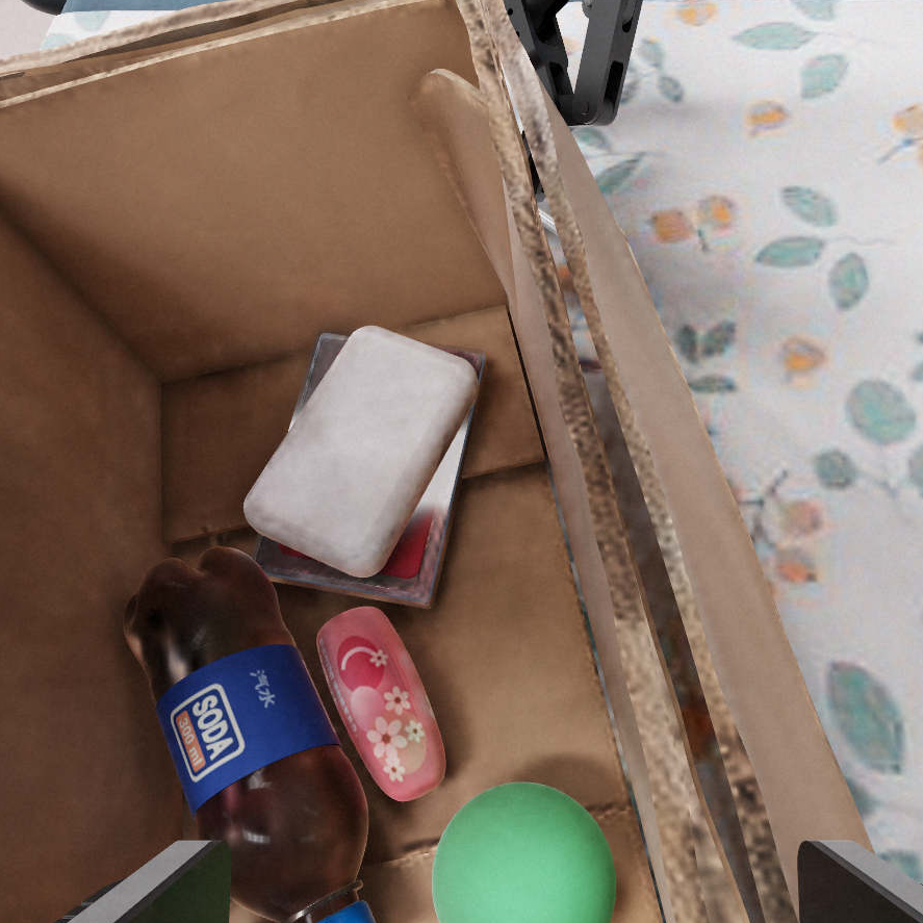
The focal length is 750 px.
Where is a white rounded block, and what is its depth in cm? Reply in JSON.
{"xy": [373, 446], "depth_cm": 32.0}
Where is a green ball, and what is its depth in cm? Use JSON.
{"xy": [517, 840], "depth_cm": 23.8}
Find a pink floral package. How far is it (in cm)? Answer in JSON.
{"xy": [416, 753], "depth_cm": 27.8}
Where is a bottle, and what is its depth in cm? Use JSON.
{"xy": [257, 749], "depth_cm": 25.8}
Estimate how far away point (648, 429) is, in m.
0.209
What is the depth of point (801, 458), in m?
0.345
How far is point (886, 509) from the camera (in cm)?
33.2
